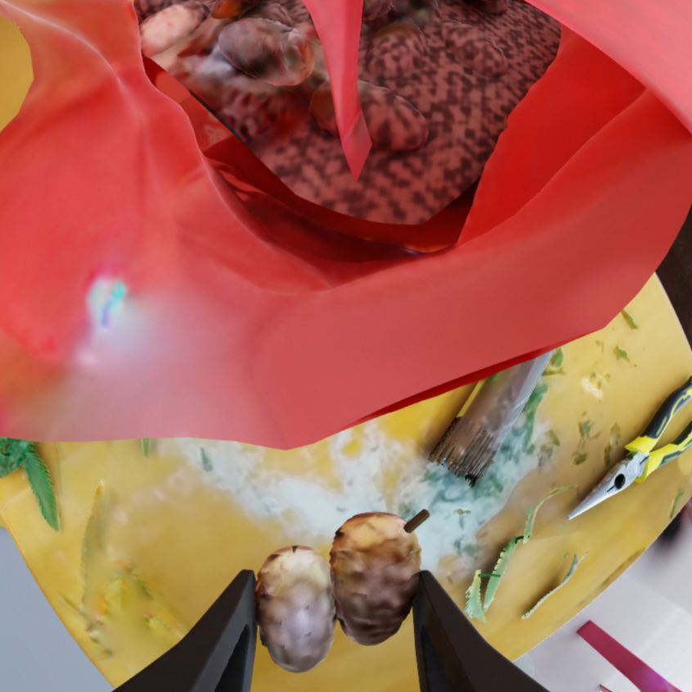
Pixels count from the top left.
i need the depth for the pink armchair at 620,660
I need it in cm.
45.9 cm.

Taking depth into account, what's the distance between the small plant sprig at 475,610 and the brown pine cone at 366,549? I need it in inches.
6.6 in.

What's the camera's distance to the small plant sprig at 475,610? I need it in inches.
7.2 in.

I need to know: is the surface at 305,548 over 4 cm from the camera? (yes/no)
Yes.

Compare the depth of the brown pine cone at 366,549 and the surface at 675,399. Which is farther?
The surface at 675,399.

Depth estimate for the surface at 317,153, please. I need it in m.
0.108 m.

